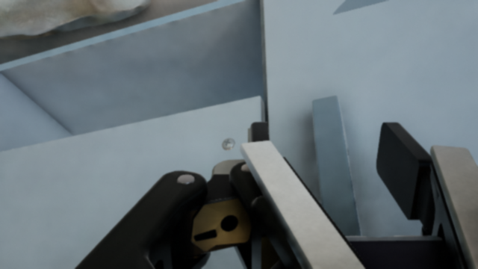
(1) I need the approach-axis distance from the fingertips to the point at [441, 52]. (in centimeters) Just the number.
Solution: 5.8
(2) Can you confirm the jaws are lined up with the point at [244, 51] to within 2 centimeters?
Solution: No
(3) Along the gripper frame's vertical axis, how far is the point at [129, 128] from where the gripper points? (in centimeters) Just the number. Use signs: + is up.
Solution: -2.9
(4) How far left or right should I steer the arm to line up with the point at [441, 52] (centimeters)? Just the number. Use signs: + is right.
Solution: +6.9
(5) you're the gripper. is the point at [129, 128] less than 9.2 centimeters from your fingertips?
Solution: No
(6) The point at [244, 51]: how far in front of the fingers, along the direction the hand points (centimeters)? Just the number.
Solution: 19.4
